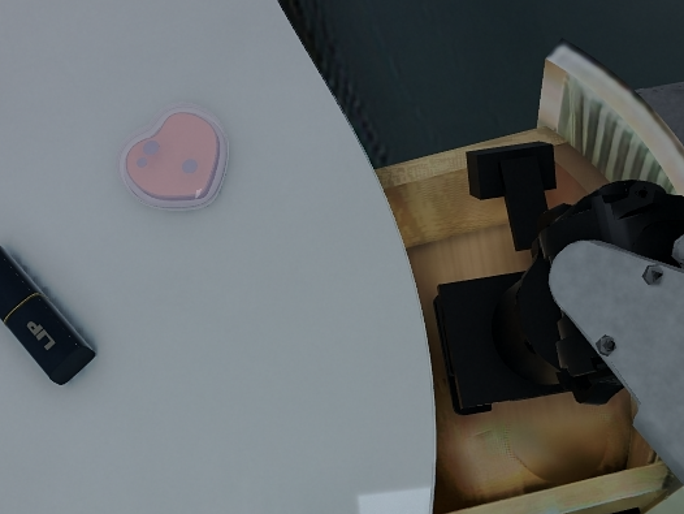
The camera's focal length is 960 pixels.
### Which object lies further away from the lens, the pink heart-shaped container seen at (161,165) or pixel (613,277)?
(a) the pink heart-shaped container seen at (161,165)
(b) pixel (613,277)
a

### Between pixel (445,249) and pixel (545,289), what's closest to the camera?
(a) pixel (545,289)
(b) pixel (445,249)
a

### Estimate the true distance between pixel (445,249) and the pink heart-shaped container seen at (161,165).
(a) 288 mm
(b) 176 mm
a

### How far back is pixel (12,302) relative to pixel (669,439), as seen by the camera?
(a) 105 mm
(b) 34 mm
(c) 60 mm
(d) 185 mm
a

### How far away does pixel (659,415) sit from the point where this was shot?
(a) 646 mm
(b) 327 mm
b

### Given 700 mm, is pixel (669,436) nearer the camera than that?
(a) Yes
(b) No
a

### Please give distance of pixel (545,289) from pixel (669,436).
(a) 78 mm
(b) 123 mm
b

